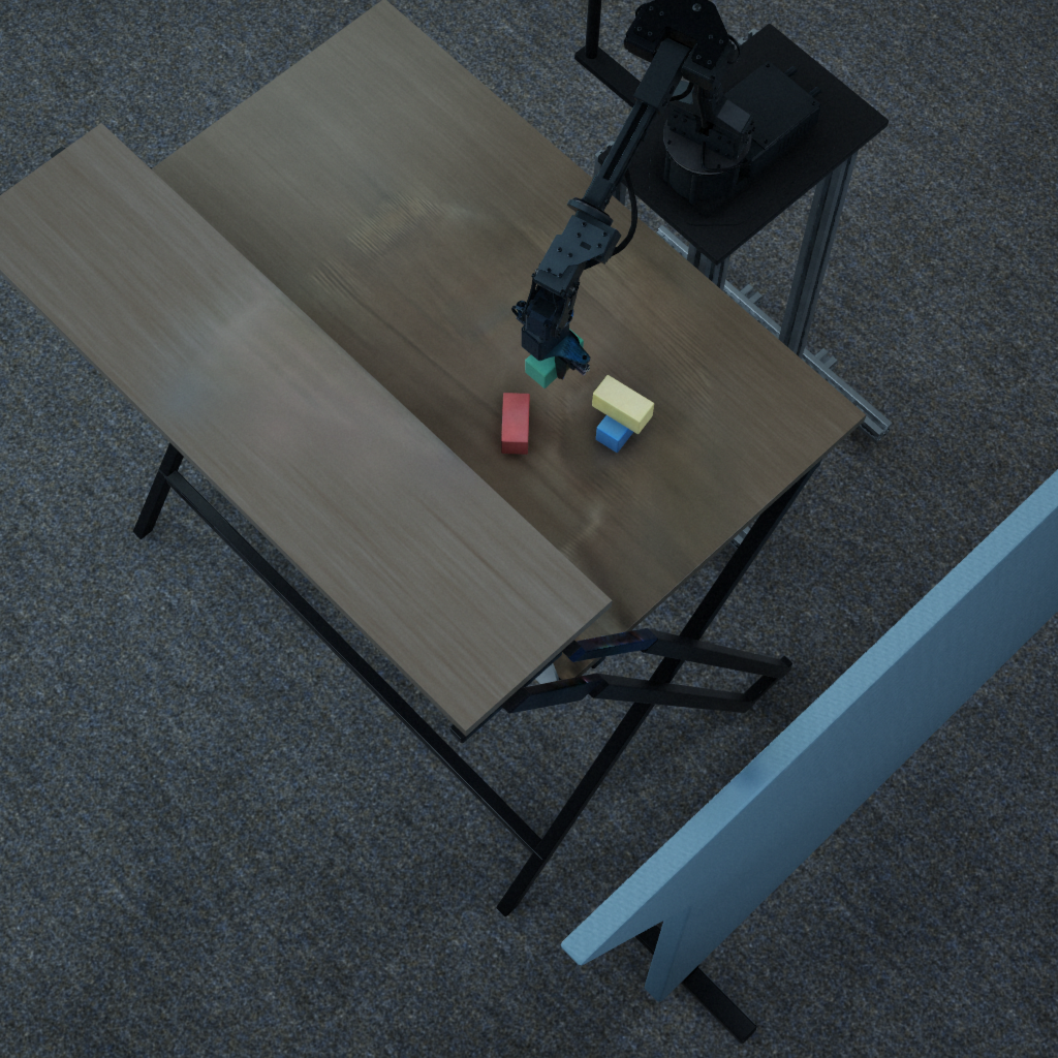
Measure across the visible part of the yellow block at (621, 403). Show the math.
True span ≈ 6.6 cm
Opposite edges: (597, 388), (648, 420)
Span in the image = √((648 - 597)² + (420 - 388)²) = 60 px
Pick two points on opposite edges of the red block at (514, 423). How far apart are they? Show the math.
True span ≈ 6.6 cm
Opposite edges: (514, 453), (516, 393)
Span in the image = √((516 - 514)² + (453 - 393)²) = 60 px
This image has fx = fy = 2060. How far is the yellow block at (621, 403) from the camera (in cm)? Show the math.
Depth = focal length × true span / span in the image = 2060 × 6.6 / 60 = 226.6 cm
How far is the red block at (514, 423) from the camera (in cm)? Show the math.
Depth = focal length × true span / span in the image = 2060 × 6.6 / 60 = 226.6 cm
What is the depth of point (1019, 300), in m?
3.235
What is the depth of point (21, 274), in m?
2.208
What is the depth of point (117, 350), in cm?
217.0
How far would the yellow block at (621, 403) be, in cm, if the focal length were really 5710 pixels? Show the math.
Depth = focal length × true span / span in the image = 5710 × 6.6 / 60 = 628.1 cm
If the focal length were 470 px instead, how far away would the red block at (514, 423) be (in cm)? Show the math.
Depth = focal length × true span / span in the image = 470 × 6.6 / 60 = 51.7 cm
